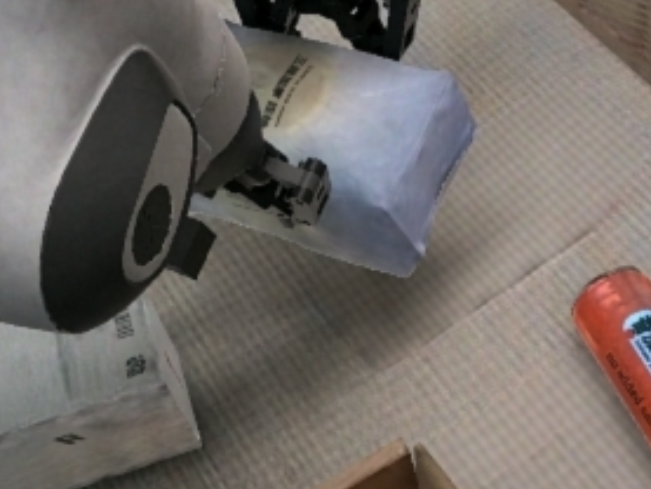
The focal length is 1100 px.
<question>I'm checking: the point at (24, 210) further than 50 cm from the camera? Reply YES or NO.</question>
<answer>NO</answer>
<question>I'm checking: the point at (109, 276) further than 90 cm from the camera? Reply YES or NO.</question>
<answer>NO</answer>
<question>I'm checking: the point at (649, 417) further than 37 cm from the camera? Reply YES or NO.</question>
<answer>YES</answer>
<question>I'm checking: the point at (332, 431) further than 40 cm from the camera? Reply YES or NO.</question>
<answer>YES</answer>
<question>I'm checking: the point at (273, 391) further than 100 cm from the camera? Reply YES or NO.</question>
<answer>NO</answer>
